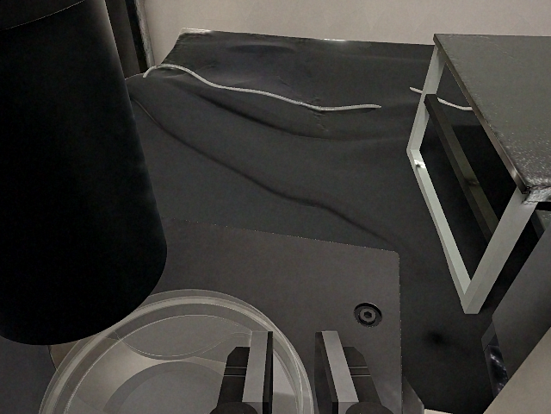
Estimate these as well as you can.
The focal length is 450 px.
Prompt: Estimate the depth separation of point column 159, row 255 relative to point column 89, row 197.
Response: 2.9 centimetres.

Prompt: Need to know if point column 1, row 215 is further from the camera than point column 178, row 260. (Y/N)
Response: N.

Prompt: Does point column 21, row 174 appear deeper in the image than point column 513, row 351? (Y/N)
Response: N.

Prompt: How far away from the viewer does point column 25, row 109 sit?
Response: 6.3 centimetres.

